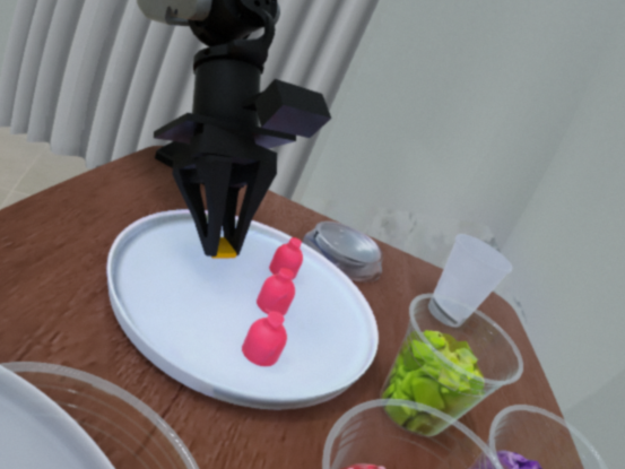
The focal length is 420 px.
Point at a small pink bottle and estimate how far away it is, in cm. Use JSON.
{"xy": [266, 342], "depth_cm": 26.6}
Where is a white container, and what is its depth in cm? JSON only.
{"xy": [468, 279], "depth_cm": 43.1}
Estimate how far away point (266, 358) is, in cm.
27.1
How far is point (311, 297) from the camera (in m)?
0.38
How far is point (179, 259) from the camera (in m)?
0.35
